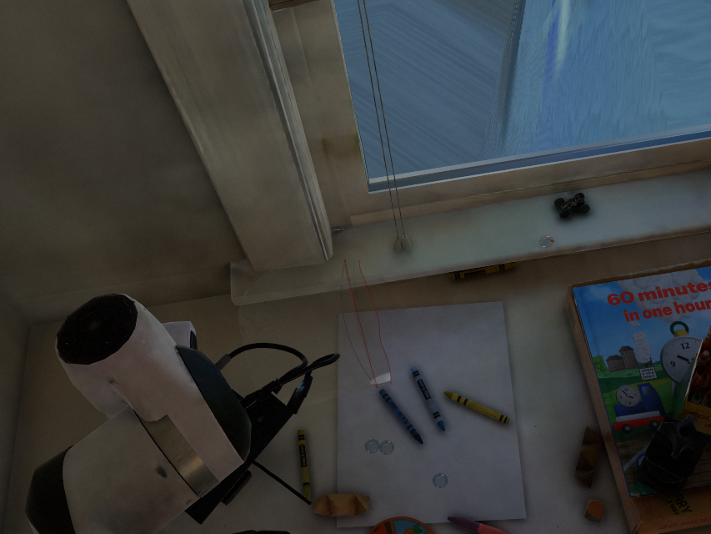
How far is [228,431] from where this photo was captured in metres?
0.655

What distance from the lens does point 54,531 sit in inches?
23.92

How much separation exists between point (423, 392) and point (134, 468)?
463 millimetres

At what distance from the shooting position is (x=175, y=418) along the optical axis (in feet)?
2.117

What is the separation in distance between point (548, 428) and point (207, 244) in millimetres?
474

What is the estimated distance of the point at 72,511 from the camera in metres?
0.616

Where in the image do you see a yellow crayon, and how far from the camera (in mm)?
(302, 440), 1013 mm

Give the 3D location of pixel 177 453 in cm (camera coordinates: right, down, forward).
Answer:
(-13.6, 14.3, 63.9)

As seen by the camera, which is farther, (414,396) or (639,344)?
(414,396)

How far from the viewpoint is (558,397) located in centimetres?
100.1

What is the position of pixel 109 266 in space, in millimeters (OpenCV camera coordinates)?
(-313, -1, 1064)

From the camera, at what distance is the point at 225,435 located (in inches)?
25.68

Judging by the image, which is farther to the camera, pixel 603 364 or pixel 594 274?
pixel 594 274

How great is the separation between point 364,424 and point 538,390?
0.217 metres

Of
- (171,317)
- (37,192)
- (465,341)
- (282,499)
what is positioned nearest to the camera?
(37,192)

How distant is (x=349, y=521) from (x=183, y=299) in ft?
1.272

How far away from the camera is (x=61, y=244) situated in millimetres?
1013

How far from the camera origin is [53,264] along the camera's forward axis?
1.049 metres
